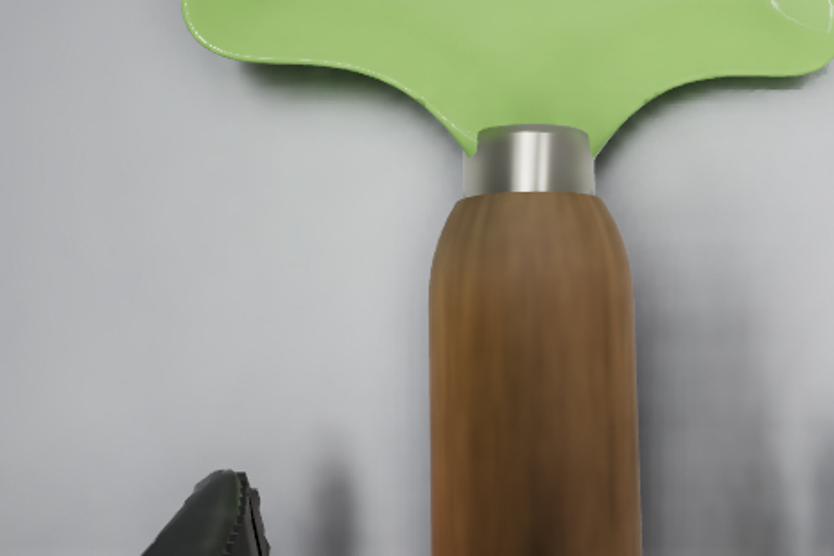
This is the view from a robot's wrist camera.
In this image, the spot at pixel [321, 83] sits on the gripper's left.
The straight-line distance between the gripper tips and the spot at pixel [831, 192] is 5.7 centimetres.
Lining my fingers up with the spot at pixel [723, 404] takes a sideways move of 1.7 centimetres right.
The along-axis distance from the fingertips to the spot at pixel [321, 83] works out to 5.9 centimetres.
